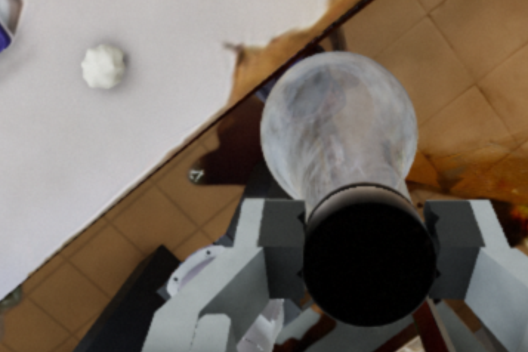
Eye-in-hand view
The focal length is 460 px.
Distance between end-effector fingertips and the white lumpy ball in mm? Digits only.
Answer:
342
